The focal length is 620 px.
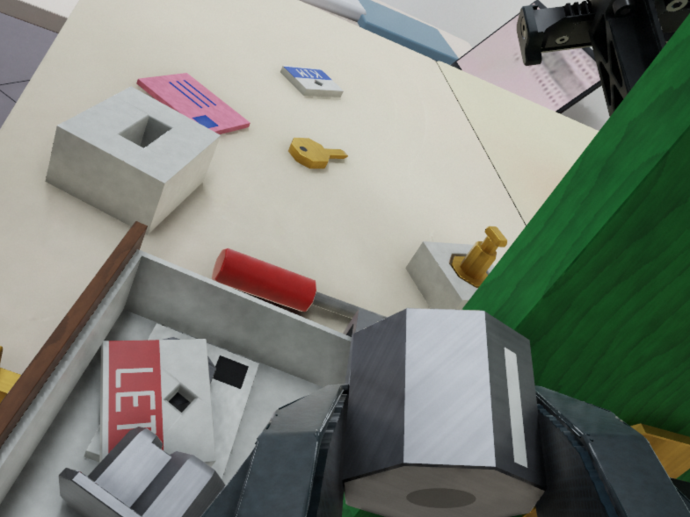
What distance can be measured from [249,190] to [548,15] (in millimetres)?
238

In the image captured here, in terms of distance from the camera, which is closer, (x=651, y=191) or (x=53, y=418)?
(x=651, y=191)

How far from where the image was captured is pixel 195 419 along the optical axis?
222 millimetres

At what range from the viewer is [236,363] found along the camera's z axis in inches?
10.44

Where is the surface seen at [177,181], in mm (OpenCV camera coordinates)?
(-84, -39, 319)

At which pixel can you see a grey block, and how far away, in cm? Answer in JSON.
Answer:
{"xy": [114, 163], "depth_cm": 30.1}

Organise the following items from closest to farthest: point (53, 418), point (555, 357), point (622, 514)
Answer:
point (622, 514) < point (555, 357) < point (53, 418)

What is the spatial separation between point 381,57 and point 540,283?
0.623 metres

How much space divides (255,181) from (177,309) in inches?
6.02

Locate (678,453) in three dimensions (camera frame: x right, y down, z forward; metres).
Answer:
(0.081, 0.047, 0.147)

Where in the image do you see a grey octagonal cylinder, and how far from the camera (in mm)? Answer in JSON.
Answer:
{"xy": [476, 387], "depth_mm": 84}

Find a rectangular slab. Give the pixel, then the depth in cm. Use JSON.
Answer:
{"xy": [307, 78], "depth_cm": 53.9}

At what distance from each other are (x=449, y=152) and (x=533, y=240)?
46.4 cm

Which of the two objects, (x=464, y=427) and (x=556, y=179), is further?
(x=556, y=179)

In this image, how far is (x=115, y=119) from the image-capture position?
0.321 m

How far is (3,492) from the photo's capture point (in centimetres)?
19.1

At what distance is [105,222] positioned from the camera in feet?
1.030

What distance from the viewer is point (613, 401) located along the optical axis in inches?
5.54

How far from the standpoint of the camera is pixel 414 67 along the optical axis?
72.6 centimetres

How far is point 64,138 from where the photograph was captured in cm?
30.0
